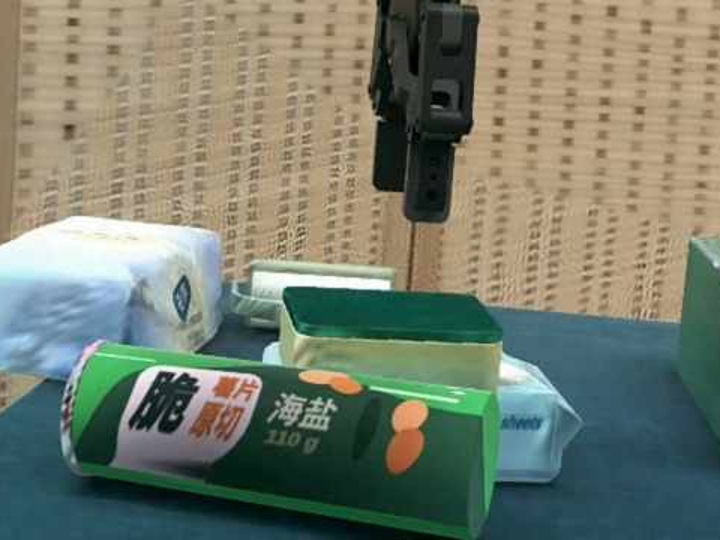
Estimate, in the real 3D scene, the distance from the green chips can at [249, 453] to the surface at [540, 14]. Report lengths in m.

The actual distance between the green chips can at [249, 453] and the surface at [540, 14] is close to 1.06 meters.

Of the surface at [540, 14] and the green chips can at [249, 453], which has the smaller depth?

Between the surface at [540, 14] and the green chips can at [249, 453], the one that comes first in depth is the green chips can at [249, 453].

Depth reading at the surface at [609, 330]? Report lengths in m.

From where the picture was taken, the surface at [609, 330] is about 1.24 meters away.

From the camera, how far is the surface at [290, 393]? Report lengths in m.

The distance from the camera to the surface at [290, 393] is 0.76 meters.

Measure how far the surface at [59, 21] and the surface at [21, 305] are from each other. Report lengths in m.

The vector from the surface at [59, 21] to the surface at [21, 305] has a length of 0.46 meters.

From the camera, how far is the surface at [674, 72]? Report lengths in m.

From the viewpoint of this photo, the surface at [674, 72] is 1.76 meters away.

